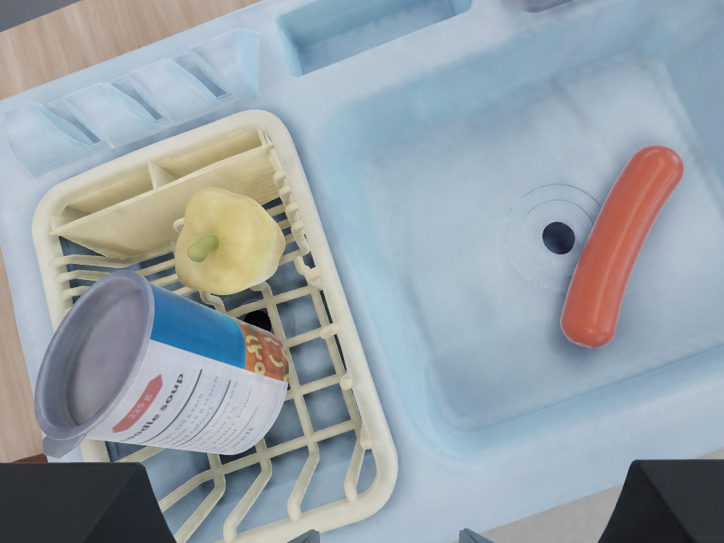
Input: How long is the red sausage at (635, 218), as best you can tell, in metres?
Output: ~0.110 metres
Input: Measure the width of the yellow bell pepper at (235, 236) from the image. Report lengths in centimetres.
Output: ~4.8 centimetres
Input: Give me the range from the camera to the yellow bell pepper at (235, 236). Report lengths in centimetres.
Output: ~20.5 centimetres
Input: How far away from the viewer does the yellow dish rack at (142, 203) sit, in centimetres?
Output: ~23.1 centimetres
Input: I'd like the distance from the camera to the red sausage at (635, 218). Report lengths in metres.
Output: ~0.242 metres
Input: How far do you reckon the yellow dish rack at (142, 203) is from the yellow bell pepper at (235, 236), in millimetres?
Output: ~61 millimetres
